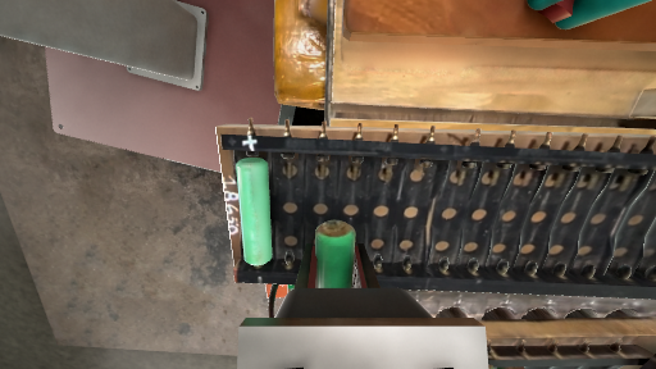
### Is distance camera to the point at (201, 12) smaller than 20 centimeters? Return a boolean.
false

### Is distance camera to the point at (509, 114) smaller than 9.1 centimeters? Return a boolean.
false

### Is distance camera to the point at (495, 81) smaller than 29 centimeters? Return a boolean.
true

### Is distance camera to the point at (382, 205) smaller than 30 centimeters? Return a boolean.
true

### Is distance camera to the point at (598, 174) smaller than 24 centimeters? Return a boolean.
true

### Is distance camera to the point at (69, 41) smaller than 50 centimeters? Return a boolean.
true

